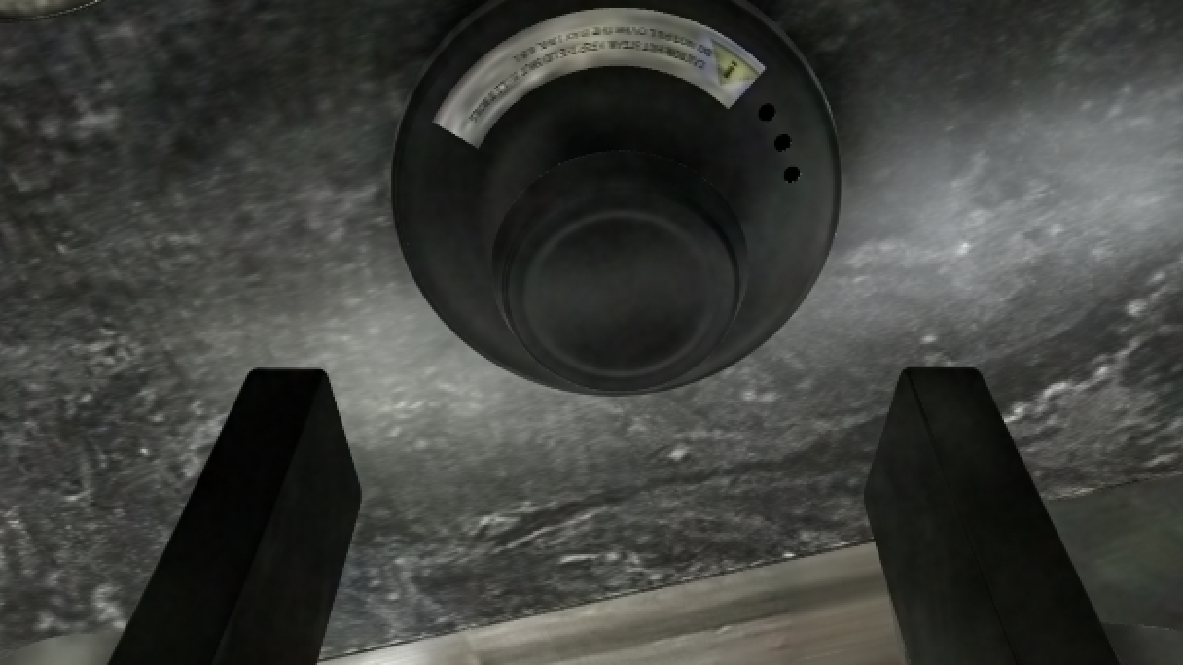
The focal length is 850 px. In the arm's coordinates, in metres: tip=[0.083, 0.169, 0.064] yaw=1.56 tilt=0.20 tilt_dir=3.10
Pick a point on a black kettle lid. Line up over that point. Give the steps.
Black kettle lid: pixel (643, 139)
Going straight down, the gripper lands at: (610, 274)
Gap right in the image: about 0.005 m
Gap up in the image: about 0.011 m
Image right, in the arm's axes = (cos(yaw), sin(yaw)) = (cos(1.56), sin(1.56)) = (0.011, 1.000)
Image up, in the arm's axes = (-sin(yaw), cos(yaw)) = (-1.000, 0.011)
Move = gap right * image right + gap up * image up = 0.005 * (0.011, 1.000) + 0.011 * (-1.000, 0.011) = (-0.011, 0.005) m
Goal = tip + move = (0.083, 0.169) + (-0.011, 0.005) = (0.072, 0.174) m
Length of the move = sqrt((-0.011)^2 + 0.005^2) = 0.012 m
Lined up to begin with (within 0.02 m)? 0.012 < 0.02, so yes
